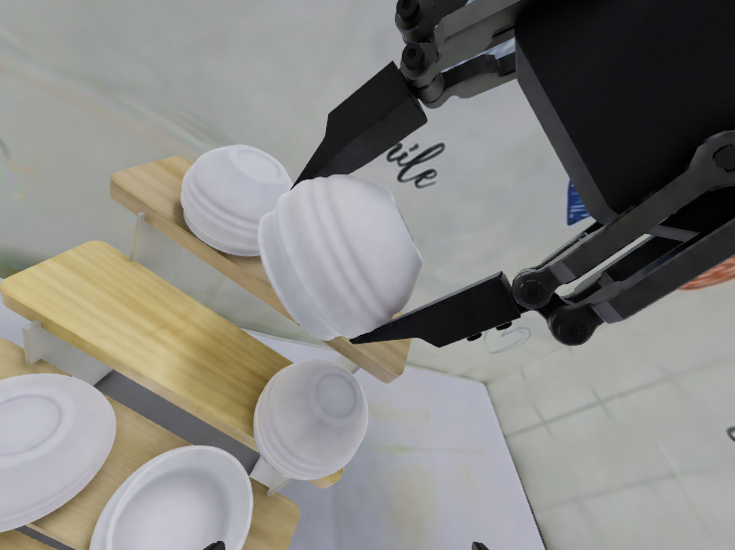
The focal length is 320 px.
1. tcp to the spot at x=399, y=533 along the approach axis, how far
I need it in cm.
Around 24.4 centimeters forward.
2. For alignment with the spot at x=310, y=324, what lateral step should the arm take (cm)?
Something like 1.4 centimeters to the left.
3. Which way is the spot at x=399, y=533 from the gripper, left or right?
That's right.
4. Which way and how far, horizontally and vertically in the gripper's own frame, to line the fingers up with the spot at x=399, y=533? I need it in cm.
Shift 2.6 centimeters to the right and 15.2 centimeters down.
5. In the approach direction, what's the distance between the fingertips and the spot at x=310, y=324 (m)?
About 0.007 meters, forward only.
